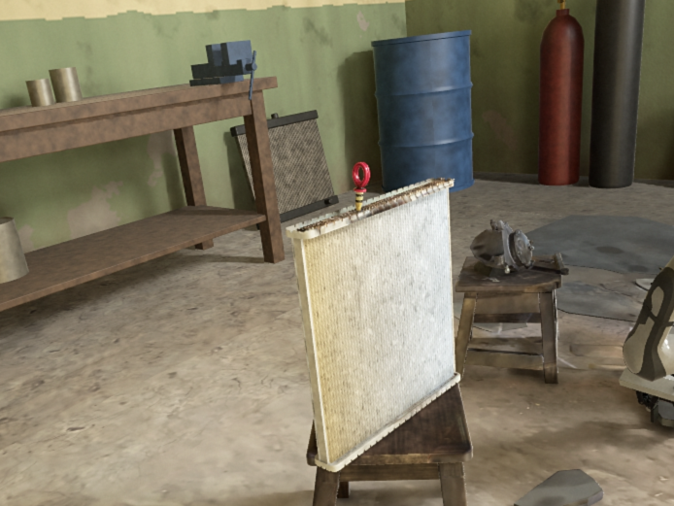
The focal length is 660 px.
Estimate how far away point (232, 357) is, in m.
2.065
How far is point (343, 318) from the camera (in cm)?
98.5
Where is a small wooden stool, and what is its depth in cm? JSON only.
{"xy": [438, 456], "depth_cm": 103.4}
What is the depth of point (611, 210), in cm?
317.2
